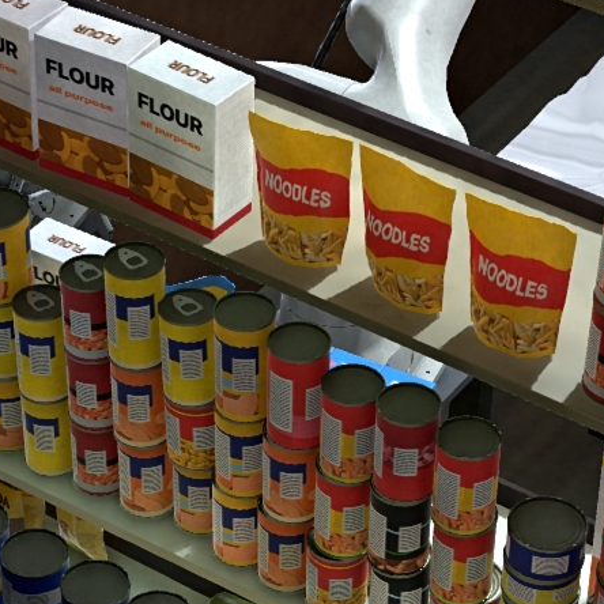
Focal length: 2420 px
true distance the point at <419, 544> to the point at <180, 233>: 1 foot.
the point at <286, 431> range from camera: 7 feet.
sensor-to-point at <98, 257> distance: 7 feet.
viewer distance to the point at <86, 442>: 7 feet.
